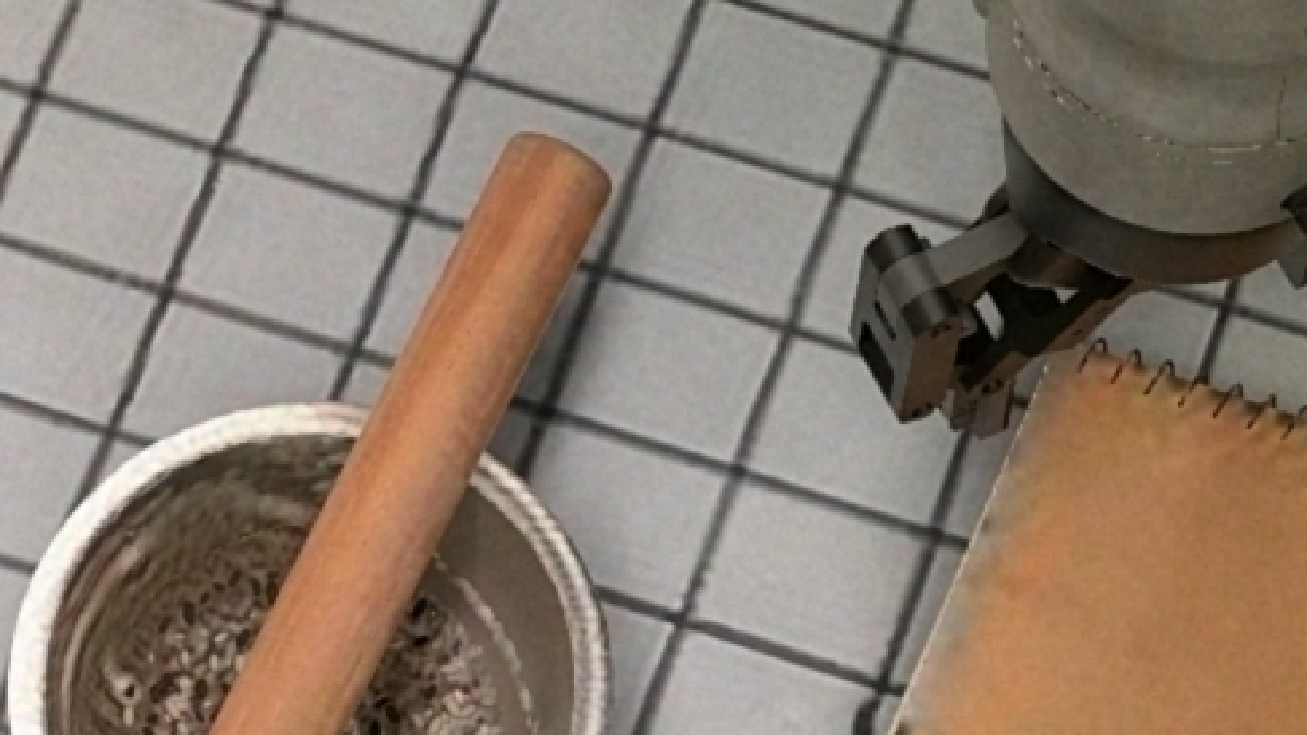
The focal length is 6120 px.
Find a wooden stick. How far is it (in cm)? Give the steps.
Location: (462, 315)
Edges: (279, 595), (386, 648)
Size in pixels = sqrt((386 - 279)**2 + (648 - 595)**2) = 119 px
Physical size ~ 2.7 cm
Depth = focal length * physical size / size in pixels = 6120 * 2.7 / 119 = 138.9 cm
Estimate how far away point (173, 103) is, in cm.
150.5
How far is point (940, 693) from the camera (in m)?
1.431
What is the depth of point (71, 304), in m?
1.491
